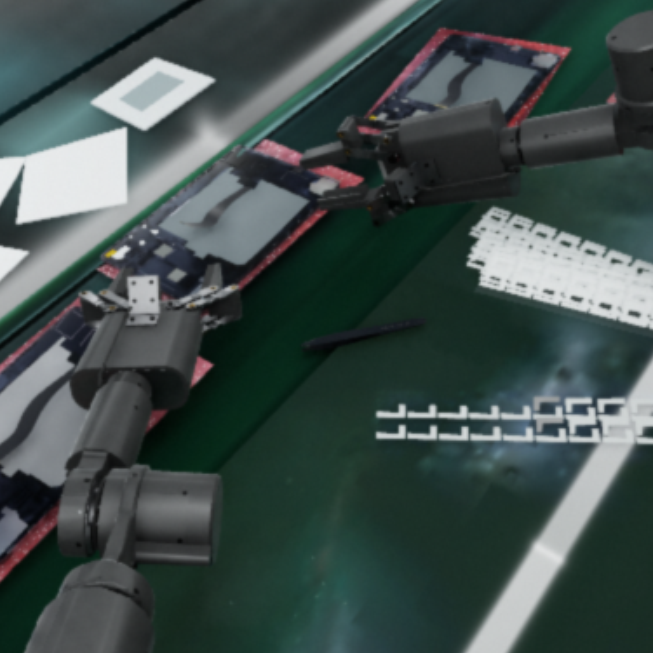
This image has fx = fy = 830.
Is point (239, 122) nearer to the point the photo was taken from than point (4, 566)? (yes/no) no
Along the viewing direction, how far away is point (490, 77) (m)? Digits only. 1.108
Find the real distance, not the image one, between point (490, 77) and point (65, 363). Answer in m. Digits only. 0.667
